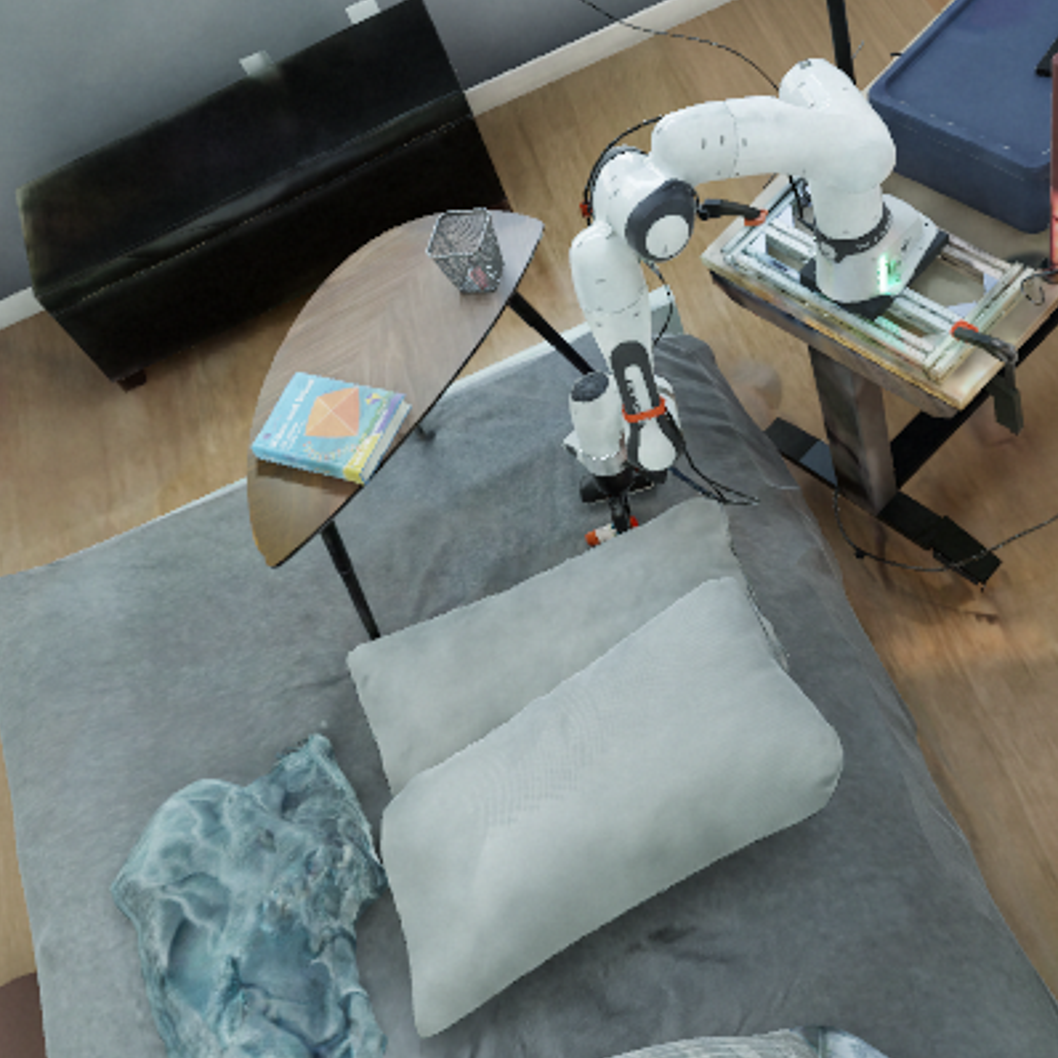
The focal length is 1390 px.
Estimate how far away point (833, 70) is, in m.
2.115
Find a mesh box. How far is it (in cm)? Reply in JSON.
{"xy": [493, 264], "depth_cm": 233.4}
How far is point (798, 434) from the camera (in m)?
3.091
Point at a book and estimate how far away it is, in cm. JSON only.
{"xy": [320, 442], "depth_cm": 229.1}
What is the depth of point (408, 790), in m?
2.334
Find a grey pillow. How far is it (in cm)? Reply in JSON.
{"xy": [668, 804], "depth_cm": 214.3}
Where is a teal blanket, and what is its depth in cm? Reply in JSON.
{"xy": [216, 952], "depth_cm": 244.8}
